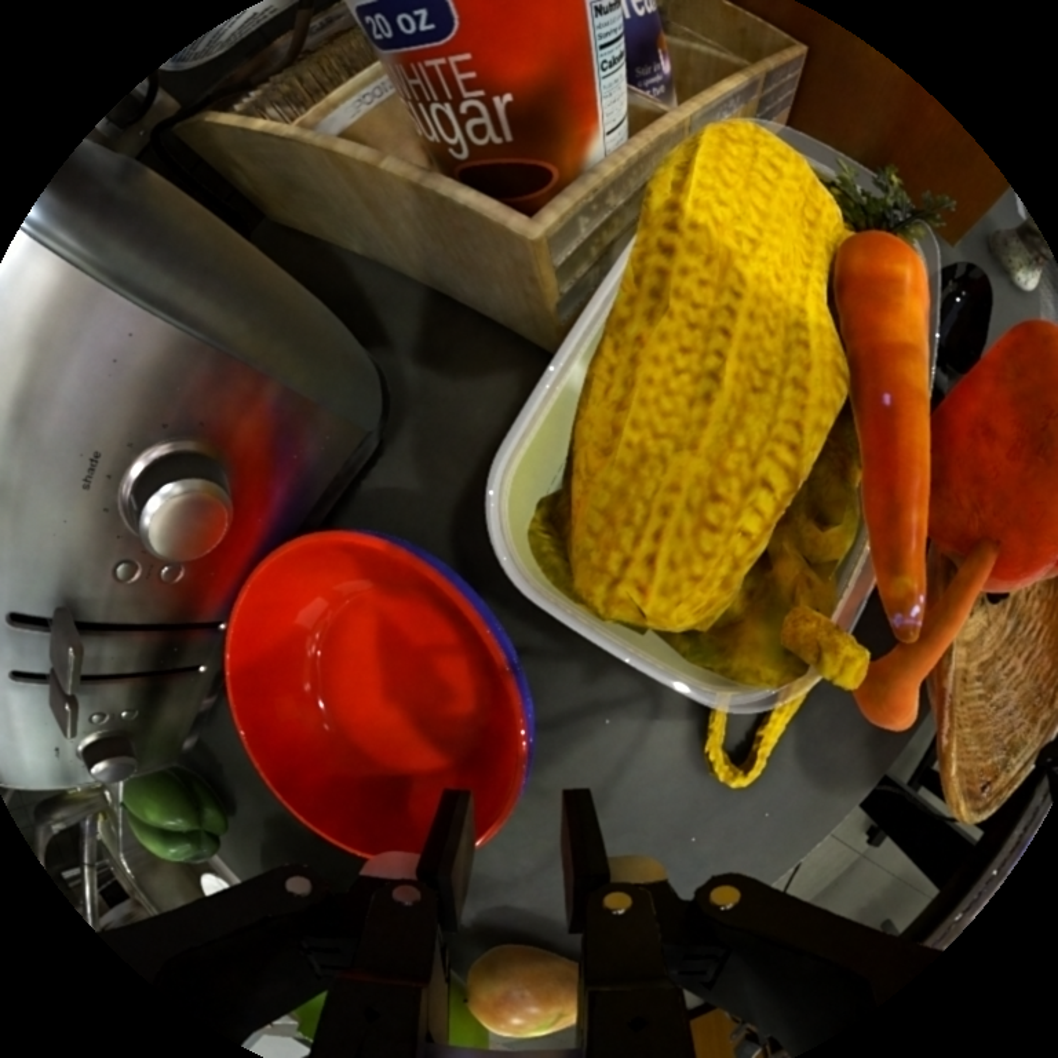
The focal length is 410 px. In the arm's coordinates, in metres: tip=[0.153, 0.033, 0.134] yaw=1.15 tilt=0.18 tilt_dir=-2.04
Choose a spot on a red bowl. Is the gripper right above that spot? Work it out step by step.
Red bowl: at (321, 634)
Where the gripper would land: (553, 712)
Offset right in the image ≈ -0.114 m
Offset up in the image ≈ 0.030 m
Image right, in the arm's axes = (cos(yaw), sin(yaw)) = (cos(1.15), sin(1.15)) = (0.408, 0.913)
Image up, in the arm's axes = (-sin(yaw), cos(yaw)) = (-0.913, 0.408)
Move = offset right × image right + offset up × image up = -0.114 × (0.408, 0.913) + 0.030 × (-0.913, 0.408) = (-0.074, -0.092) m
New position = tip + move = (0.153, 0.033) + (-0.074, -0.092) = (0.079, -0.059) m
Length of the move = √((-0.074)² + (-0.092)²) = 0.118 m
Lined up (within 0.02 m)? 0.118 ≥ 0.02, so no
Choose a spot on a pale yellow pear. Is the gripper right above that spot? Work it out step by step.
Pale yellow pear: at (540, 978)
Where the gripper would land: (553, 712)
Offset right in the image ≈ 0.004 m
Offset up in the image ≈ -0.157 m
Image right, in the arm's axes = (cos(yaw), sin(yaw)) = (cos(1.15), sin(1.15)) = (0.408, 0.913)
Image up, in the arm's axes = (-sin(yaw), cos(yaw)) = (-0.913, 0.408)
Move = offset right × image right + offset up × image up = 0.004 × (0.408, 0.913) + (-0.157) × (-0.913, 0.408) = (0.145, -0.060) m
New position = tip + move = (0.153, 0.033) + (0.145, -0.060) = (0.298, -0.027) m
Length of the move = √(0.145² + (-0.060)²) = 0.157 m
Lined up (within 0.02 m)? 0.157 ≥ 0.02, so no
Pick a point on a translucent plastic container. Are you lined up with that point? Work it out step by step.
Translucent plastic container: at (529, 447)
Where the gripper would land: (553, 712)
Offset right in the image ≈ 0.000 m
Offset up in the image ≈ 0.104 m
Image right, in the arm's axes = (cos(yaw), sin(yaw)) = (cos(1.15), sin(1.15)) = (0.408, 0.913)
Image up, in the arm's axes = (-sin(yaw), cos(yaw)) = (-0.913, 0.408)
Move = offset right × image right + offset up × image up = 0.000 × (0.408, 0.913) + 0.104 × (-0.913, 0.408) = (-0.095, 0.042) m
New position = tip + move = (0.153, 0.033) + (-0.095, 0.042) = (0.058, 0.075) m
Length of the move = √((-0.095)² + 0.042²) = 0.104 m
Lined up (within 0.02 m)? 0.104 ≥ 0.02, so no
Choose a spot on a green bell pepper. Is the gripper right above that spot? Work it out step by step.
Green bell pepper: at (171, 810)
Where the gripper would land: (553, 712)
Offset right in the image ≈ -0.241 m
Offset up in the image ≈ -0.107 m
Image right, in the arm's axes = (cos(yaw), sin(yaw)) = (cos(1.15), sin(1.15)) = (0.408, 0.913)
Image up, in the arm's axes = (-sin(yaw), cos(yaw)) = (-0.913, 0.408)
Move = offset right × image right + offset up × image up = -0.241 × (0.408, 0.913) + (-0.107) × (-0.913, 0.408) = (-0.001, -0.264) m
New position = tip + move = (0.153, 0.033) + (-0.001, -0.264) = (0.152, -0.231) m
Length of the move = √((-0.001)² + (-0.264)²) = 0.264 m
Lined up (within 0.02 m)? 0.264 ≥ 0.02, so no
